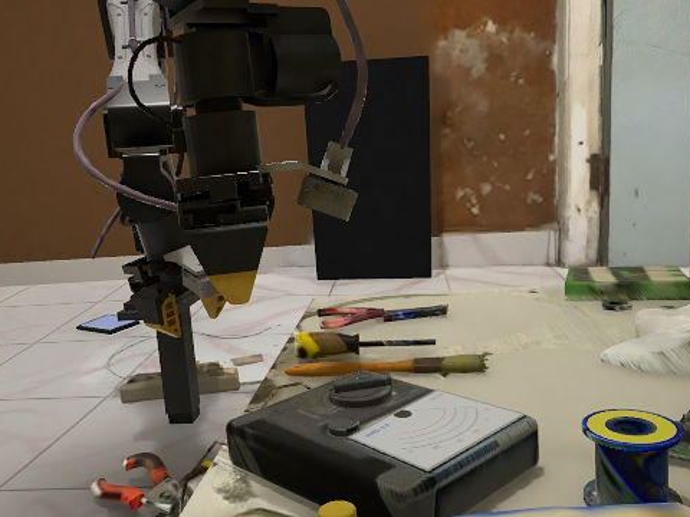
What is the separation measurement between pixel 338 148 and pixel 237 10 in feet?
0.421

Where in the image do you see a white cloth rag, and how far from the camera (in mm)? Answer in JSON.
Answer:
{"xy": [666, 345], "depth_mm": 556}

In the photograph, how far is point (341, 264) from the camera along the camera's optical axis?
1862 millimetres

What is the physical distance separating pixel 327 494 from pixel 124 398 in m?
0.824

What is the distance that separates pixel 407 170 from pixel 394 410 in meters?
1.415

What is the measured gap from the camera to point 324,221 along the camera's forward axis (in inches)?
72.76

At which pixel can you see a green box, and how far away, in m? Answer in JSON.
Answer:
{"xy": [575, 289], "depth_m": 0.833}

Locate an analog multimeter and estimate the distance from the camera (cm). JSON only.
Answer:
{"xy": [396, 445], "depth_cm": 37.9}

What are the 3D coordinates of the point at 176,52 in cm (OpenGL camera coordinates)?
(-12.4, 15.2, -48.3)

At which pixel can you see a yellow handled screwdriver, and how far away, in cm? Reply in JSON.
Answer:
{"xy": [304, 342], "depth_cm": 65.9}

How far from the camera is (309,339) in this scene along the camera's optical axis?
66.0 centimetres

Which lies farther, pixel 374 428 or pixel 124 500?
pixel 124 500

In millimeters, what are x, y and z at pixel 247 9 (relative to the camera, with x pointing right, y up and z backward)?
(-71, 183, -483)

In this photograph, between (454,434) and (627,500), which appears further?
(454,434)

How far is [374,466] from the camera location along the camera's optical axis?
357 millimetres

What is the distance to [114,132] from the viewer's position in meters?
0.711

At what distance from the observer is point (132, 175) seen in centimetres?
65.7

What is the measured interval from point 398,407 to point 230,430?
0.112 m

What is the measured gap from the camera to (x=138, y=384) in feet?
3.655

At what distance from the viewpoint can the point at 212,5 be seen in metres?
0.456

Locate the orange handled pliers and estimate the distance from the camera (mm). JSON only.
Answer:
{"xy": [158, 497], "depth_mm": 702}
